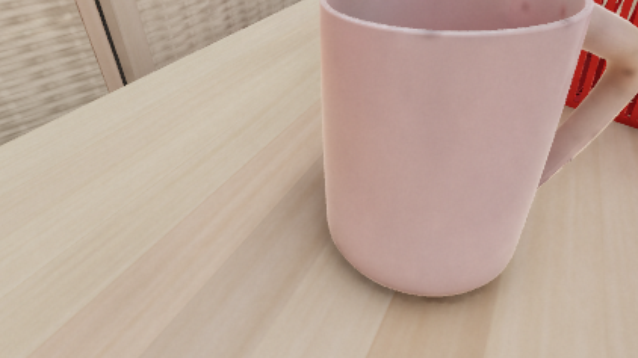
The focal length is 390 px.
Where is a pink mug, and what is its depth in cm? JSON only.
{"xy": [421, 118], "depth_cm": 10.4}
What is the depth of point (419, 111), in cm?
10.3
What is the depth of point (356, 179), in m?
0.13
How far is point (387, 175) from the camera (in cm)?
11.8
